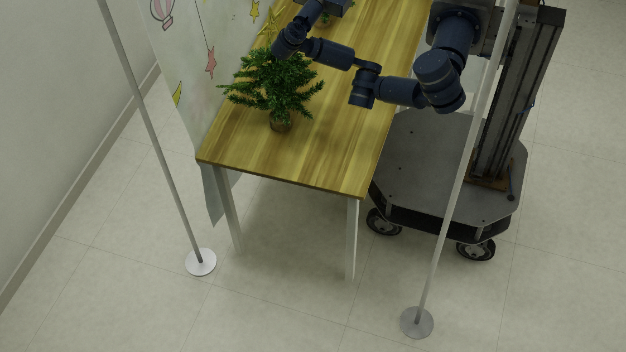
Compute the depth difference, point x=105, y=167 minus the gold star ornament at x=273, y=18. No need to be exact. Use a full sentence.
The additional distance from the camera to point x=105, y=167, beyond the gold star ornament at x=273, y=18, is 1.2 meters.
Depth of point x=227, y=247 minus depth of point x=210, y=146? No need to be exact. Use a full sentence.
Subtracting the depth of point x=210, y=146 from that of point x=227, y=247 gives 0.6 meters.
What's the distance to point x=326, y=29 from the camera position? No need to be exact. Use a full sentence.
The depth of point x=326, y=29 is 2.4 meters.
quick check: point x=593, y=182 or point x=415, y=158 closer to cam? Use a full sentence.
Between point x=415, y=158 and point x=593, y=182, the nearer to the camera turns out to be point x=415, y=158.
